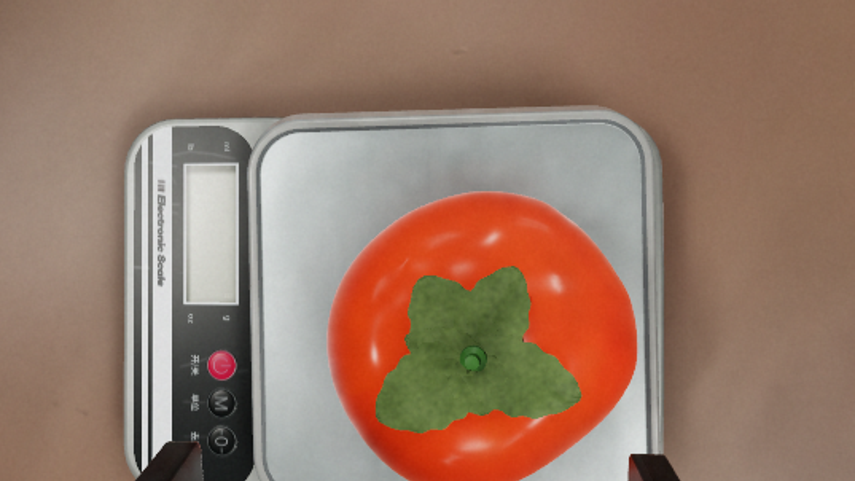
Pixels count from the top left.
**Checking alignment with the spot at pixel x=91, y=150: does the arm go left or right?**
Left

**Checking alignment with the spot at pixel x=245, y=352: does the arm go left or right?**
Left

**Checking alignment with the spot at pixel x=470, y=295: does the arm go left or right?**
Right

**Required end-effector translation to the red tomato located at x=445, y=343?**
Right 6 mm; up 17 mm; forward 34 mm

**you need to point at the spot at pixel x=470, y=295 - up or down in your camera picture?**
Up

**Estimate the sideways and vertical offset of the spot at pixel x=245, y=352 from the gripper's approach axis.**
Left 69 mm; down 13 mm

